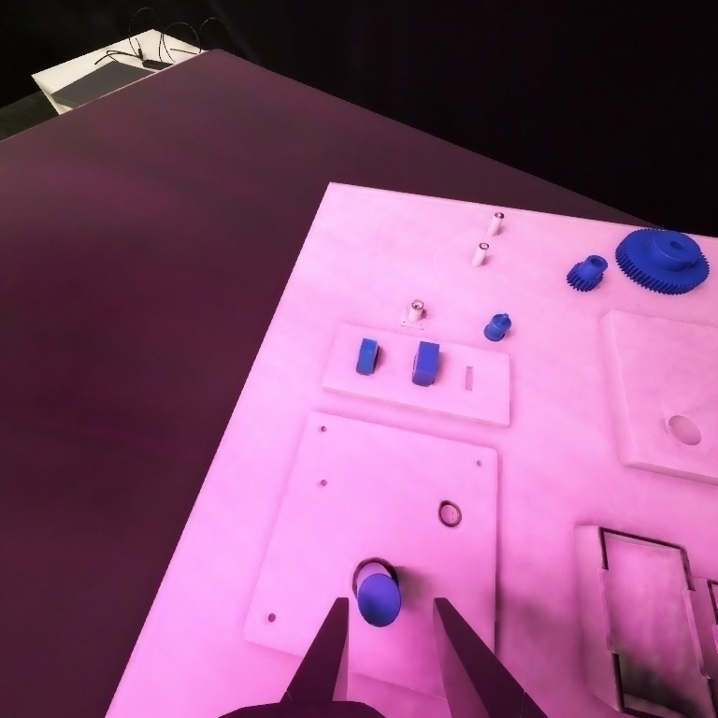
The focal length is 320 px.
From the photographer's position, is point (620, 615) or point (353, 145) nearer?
point (620, 615)

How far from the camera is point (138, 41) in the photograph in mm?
956

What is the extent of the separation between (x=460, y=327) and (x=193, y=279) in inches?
8.39

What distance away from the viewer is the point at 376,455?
182 millimetres

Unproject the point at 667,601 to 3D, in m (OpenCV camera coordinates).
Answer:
(0.144, 0.113, 0.151)

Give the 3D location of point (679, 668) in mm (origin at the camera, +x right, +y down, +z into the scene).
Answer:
(139, 134, 140)

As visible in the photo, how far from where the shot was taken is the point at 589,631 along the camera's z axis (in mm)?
148

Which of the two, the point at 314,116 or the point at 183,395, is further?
the point at 314,116

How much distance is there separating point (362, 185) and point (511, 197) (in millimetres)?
145

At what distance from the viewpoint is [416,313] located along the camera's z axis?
22.5 centimetres

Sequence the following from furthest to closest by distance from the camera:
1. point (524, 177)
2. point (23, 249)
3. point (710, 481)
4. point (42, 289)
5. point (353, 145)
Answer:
point (353, 145) > point (524, 177) > point (23, 249) > point (42, 289) > point (710, 481)

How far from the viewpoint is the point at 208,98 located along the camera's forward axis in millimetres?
397

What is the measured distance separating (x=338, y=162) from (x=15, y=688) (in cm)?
42.5

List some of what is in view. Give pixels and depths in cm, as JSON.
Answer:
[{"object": "small blue gear", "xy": [582, 281], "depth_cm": 24.4}, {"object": "large blue disc", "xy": [673, 270], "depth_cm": 24.5}, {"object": "small blue stepped cylinder", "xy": [493, 334], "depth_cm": 22.4}, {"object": "small blue block", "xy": [363, 365], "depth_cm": 20.1}]

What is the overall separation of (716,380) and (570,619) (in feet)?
0.555

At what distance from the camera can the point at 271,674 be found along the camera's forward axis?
14.6cm

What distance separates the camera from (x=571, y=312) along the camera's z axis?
0.788ft

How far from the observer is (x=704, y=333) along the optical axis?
216 mm
